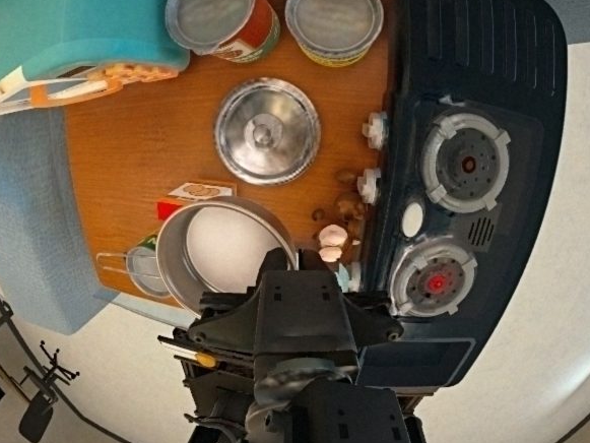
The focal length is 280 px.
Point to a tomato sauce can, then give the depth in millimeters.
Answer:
(234, 6), 138 millimeters

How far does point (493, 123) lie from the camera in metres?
0.173

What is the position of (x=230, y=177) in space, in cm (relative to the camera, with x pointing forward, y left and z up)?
(26.7, 6.4, 4.4)

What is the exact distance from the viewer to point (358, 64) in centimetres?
20.9

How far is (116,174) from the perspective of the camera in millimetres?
284

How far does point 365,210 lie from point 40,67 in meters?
0.264

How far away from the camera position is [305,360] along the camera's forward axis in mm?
67

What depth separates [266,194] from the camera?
0.270m

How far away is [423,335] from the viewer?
263 mm

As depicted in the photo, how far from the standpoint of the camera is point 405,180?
8.05 inches

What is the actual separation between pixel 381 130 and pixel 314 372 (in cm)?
18.6

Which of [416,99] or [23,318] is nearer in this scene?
[416,99]

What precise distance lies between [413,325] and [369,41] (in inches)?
10.30

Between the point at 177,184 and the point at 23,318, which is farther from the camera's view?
the point at 23,318

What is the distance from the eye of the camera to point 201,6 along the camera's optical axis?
140 millimetres

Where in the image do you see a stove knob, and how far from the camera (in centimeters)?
[363,188], 22.2 centimeters

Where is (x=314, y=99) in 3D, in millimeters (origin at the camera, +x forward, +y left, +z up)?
(227, -18, 107)

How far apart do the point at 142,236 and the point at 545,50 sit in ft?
1.549

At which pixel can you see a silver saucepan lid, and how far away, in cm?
(254,121), 23.9 cm

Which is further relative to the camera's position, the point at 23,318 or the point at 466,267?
the point at 23,318
